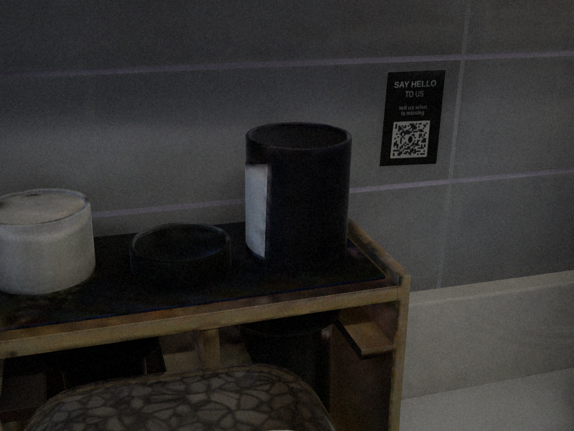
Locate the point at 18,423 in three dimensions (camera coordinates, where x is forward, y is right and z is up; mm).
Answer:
(454, -176, -136)

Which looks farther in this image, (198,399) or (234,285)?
(234,285)

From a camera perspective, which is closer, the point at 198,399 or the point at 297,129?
the point at 198,399

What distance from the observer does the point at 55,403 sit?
0.324 meters

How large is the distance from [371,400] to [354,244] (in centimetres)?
11.5

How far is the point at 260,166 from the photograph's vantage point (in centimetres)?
42.5

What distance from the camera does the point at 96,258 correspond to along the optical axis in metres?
0.456

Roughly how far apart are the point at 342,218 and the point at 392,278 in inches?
1.95

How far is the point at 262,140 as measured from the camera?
0.442 metres

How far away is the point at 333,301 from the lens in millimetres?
423

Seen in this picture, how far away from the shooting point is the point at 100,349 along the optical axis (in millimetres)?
433

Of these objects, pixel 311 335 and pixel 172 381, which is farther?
pixel 311 335

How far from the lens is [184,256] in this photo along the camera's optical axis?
1.408ft

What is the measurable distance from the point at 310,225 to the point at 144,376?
14.1 cm

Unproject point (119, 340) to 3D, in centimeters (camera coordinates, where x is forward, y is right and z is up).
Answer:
(38.9, -9.4, -7.0)

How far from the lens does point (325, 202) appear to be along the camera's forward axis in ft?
1.407

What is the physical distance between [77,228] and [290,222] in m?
0.128
